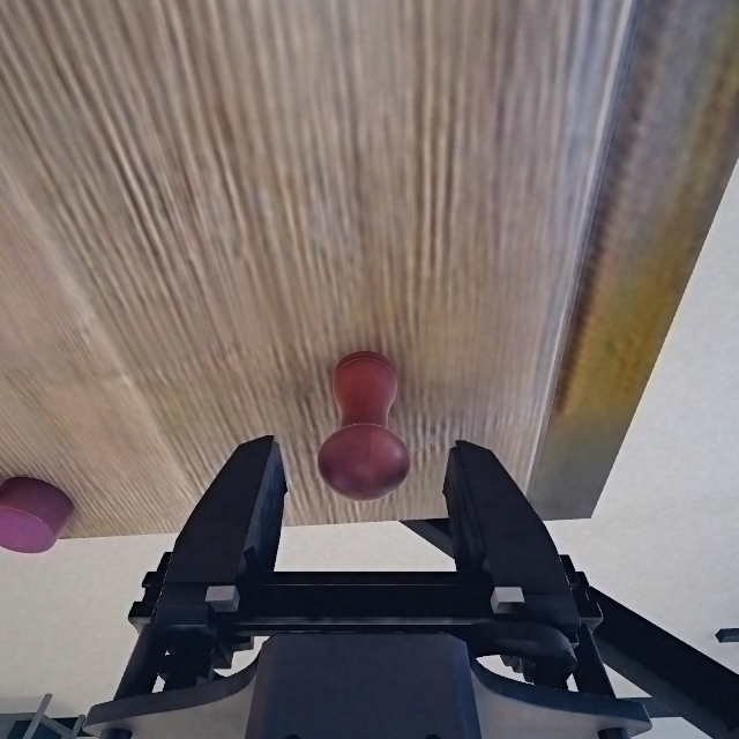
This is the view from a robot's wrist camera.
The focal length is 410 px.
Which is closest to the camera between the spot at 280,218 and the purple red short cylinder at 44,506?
spot at 280,218

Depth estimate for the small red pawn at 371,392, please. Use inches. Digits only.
5.7

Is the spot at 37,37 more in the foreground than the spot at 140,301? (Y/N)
Y

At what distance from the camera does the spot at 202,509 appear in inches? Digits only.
3.9

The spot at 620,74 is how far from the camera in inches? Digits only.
4.2

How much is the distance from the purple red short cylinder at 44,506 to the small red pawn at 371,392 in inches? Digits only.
7.0

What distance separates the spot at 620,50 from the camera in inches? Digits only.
4.2

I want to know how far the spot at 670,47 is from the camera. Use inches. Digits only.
4.0

